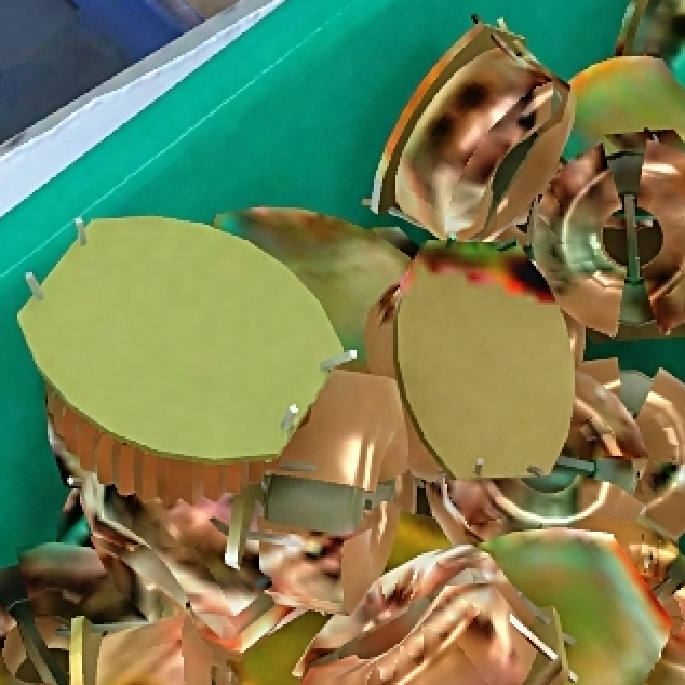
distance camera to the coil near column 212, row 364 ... 192 mm.
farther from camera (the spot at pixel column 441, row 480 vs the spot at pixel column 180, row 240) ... The spot at pixel column 441, row 480.
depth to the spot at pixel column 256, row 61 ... 244 mm.
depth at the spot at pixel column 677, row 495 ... 259 mm.
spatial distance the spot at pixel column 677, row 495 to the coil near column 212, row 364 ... 94 mm.
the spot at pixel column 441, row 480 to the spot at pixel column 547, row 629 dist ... 34 mm.
